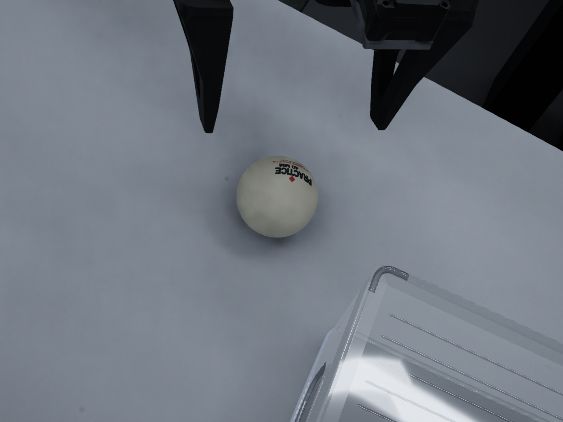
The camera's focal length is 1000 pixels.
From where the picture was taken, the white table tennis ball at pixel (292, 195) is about 47.2 cm away.
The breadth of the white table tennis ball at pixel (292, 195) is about 3.9 cm.
